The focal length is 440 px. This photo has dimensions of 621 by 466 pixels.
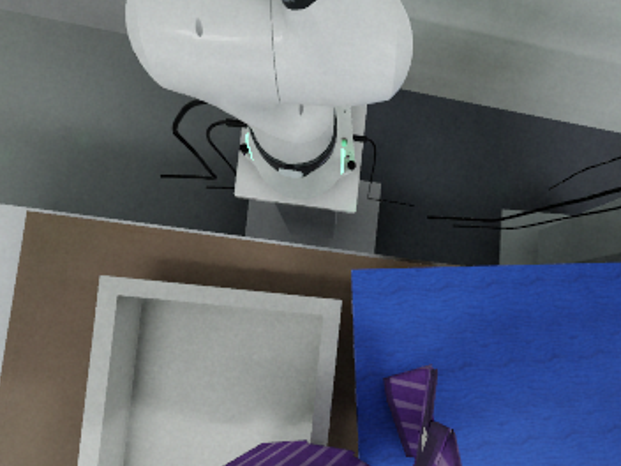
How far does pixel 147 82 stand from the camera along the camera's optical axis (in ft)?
5.048

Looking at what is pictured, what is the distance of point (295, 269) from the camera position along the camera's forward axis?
0.669 meters

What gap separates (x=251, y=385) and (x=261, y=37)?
44.2 cm

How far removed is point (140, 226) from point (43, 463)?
1.132 ft

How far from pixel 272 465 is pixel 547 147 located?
4.633 feet

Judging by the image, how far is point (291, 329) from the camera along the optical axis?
650 millimetres

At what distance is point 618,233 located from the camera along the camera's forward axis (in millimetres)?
956

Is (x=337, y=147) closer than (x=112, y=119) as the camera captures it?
Yes

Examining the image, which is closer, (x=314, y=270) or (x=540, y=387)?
(x=540, y=387)

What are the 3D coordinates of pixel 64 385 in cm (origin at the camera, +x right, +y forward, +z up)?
(-32.6, 65.6, -21.5)

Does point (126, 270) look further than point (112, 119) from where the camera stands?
No

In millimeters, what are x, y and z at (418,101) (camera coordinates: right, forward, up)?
(371, 1498, 421)

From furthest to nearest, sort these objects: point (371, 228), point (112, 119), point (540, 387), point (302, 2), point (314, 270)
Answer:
1. point (112, 119)
2. point (371, 228)
3. point (314, 270)
4. point (540, 387)
5. point (302, 2)

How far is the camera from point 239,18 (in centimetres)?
41.8

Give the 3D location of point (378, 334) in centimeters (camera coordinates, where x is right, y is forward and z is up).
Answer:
(8.9, 54.7, -13.1)

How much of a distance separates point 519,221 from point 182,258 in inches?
44.99

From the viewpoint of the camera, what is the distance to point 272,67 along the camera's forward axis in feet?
1.414

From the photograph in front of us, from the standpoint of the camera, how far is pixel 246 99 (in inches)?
18.47

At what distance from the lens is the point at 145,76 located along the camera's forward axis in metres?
1.542

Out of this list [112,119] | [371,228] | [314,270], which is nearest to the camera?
[314,270]

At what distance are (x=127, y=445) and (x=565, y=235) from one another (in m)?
1.193

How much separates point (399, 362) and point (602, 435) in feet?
1.000

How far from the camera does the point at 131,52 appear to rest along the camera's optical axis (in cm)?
155.6
